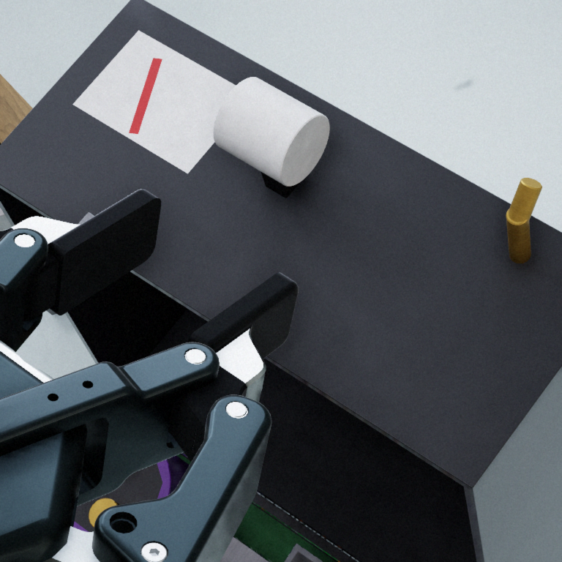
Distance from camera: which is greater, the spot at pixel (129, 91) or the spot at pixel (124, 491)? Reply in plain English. The spot at pixel (124, 491), I'd say.
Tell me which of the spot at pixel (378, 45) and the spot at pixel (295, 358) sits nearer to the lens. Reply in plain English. That's the spot at pixel (295, 358).
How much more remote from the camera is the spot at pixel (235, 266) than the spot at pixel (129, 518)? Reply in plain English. Depth difference is 11.6 cm.
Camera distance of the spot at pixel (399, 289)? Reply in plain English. Around 46.2 cm.
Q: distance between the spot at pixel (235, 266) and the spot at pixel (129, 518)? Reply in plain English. Straight line: 13.0 cm.
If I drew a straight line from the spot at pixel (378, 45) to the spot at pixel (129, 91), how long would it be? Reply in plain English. My estimate is 24.0 cm.
